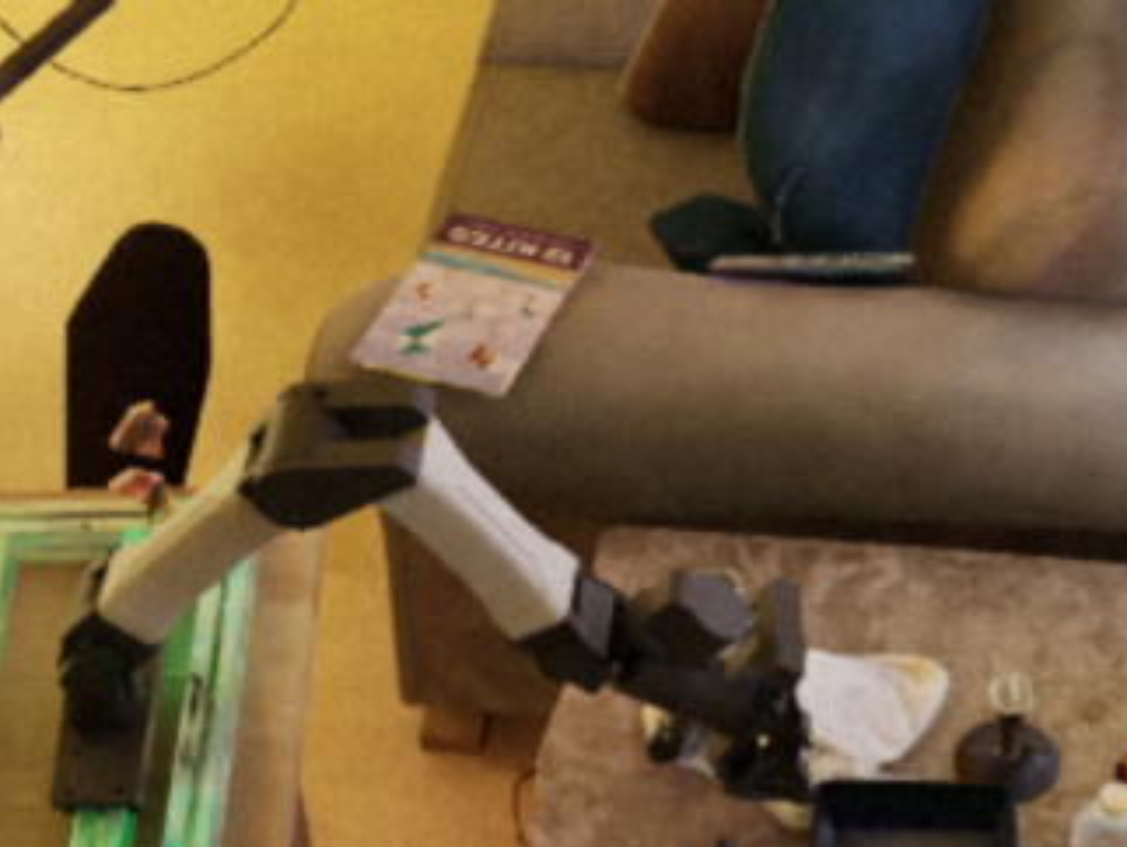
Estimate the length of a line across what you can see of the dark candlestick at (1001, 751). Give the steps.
True span ≈ 9.2 cm
Edges: (964, 735), (1060, 776)
Span in pixels = √((1060 − 964)² + (776 − 735)²) = 104 px
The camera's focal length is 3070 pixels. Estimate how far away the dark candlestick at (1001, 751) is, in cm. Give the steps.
Distance from the camera = focal length × true span / span in pixels = 3070 × 9.2 / 104 = 271.6 cm
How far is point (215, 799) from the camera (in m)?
2.436
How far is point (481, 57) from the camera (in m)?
3.543
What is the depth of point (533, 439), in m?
2.835
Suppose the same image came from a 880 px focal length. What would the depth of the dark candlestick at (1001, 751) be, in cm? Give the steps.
Distance from the camera = focal length × true span / span in pixels = 880 × 9.2 / 104 = 77.8 cm
